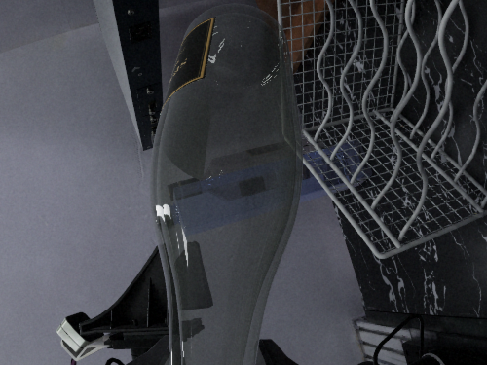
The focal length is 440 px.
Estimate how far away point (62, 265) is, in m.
0.792
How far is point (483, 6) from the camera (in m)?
0.312
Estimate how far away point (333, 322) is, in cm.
82.1
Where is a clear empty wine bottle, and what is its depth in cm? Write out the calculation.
Location: (244, 183)
Edge pixels: (151, 218), (295, 218)
Apparent size = 295 - 151 = 144 px
True size ≈ 6.4 cm
Depth = focal length * true size / apparent size = 440 * 6.4 / 144 = 19.6 cm
